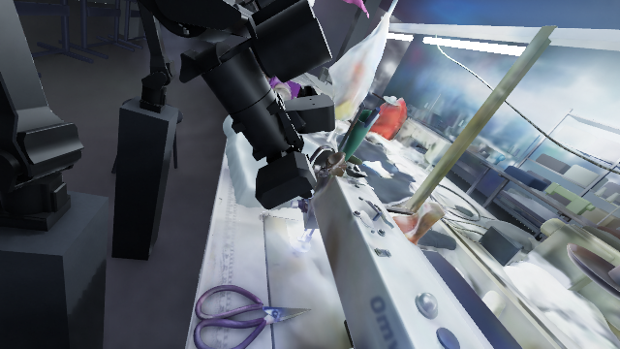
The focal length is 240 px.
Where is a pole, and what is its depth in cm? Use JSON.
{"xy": [440, 172], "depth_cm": 86.0}
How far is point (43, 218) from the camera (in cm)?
35.7
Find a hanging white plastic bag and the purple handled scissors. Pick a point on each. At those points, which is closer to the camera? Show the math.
Hanging white plastic bag: at (361, 66), depth ≈ 98.0 cm
Purple handled scissors: at (226, 323), depth ≈ 35.3 cm
Compare the depths: 35.3 < 98.0
Closer: purple handled scissors
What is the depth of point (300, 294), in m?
0.455
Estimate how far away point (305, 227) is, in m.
0.504
